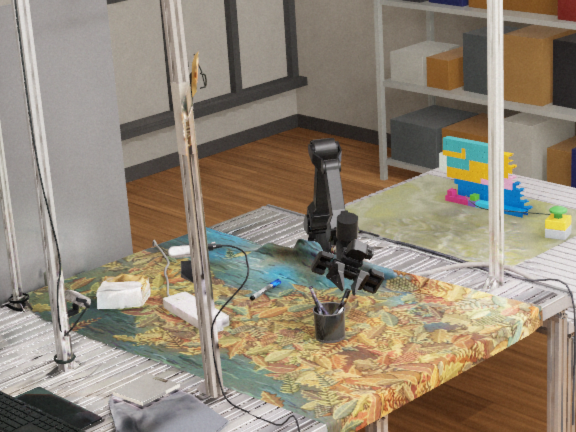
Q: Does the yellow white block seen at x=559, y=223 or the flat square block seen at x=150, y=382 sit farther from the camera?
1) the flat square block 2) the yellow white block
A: 2
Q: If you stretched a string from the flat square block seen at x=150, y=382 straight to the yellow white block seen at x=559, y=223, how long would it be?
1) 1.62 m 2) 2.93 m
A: 1
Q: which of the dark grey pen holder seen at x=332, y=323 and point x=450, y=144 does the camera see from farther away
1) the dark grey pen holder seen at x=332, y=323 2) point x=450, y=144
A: 2
